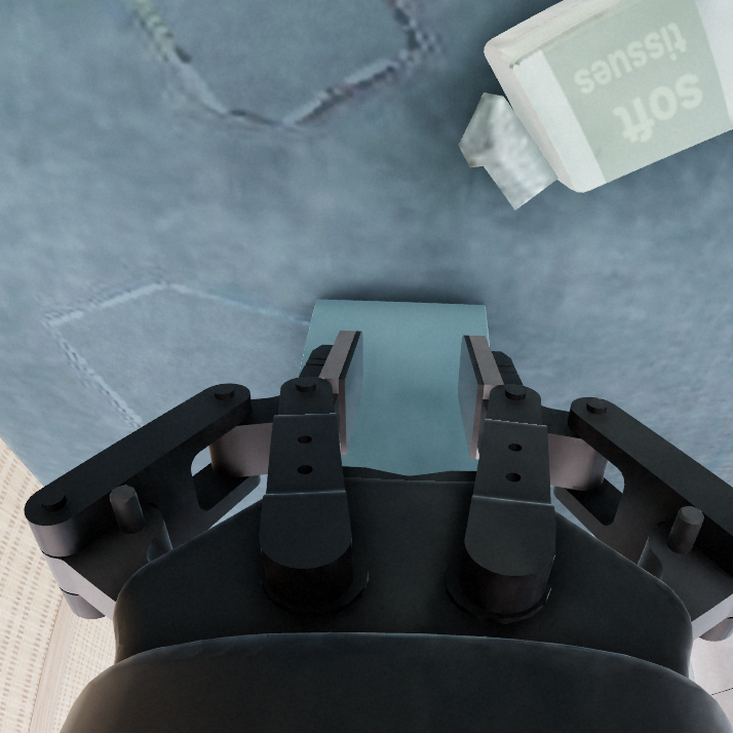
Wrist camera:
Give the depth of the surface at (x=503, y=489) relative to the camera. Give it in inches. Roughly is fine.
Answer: 3
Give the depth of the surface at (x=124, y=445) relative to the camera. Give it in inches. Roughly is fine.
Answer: 4
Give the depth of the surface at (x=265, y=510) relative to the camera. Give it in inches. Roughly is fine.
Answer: 3
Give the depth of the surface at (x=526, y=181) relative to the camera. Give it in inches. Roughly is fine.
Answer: 6
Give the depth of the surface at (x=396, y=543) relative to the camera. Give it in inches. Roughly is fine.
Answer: 3
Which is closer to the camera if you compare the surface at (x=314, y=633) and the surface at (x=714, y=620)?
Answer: surface at (x=314, y=633)
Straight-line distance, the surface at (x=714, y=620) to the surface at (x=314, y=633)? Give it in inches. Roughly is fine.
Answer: 3
